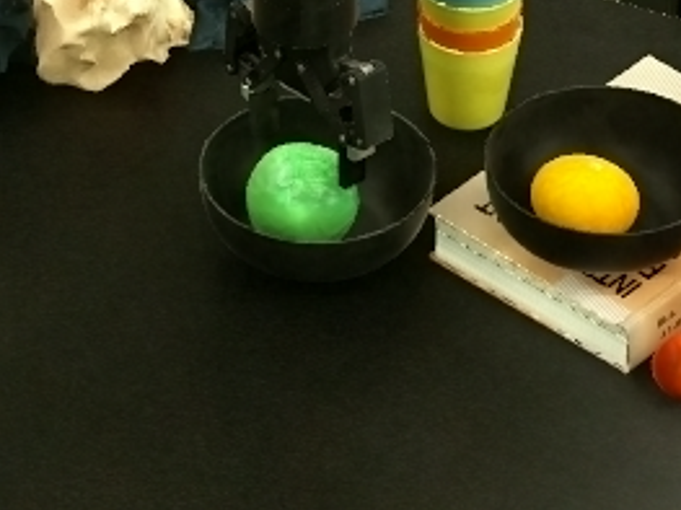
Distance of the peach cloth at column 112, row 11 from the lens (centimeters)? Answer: About 305 centimeters.
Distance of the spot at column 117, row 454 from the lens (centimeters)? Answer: About 279 centimeters.
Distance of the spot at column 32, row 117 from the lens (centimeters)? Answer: About 307 centimeters.
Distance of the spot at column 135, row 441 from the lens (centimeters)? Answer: About 280 centimeters.
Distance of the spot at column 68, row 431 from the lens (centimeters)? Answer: About 281 centimeters.
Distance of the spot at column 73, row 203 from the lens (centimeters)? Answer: About 299 centimeters.
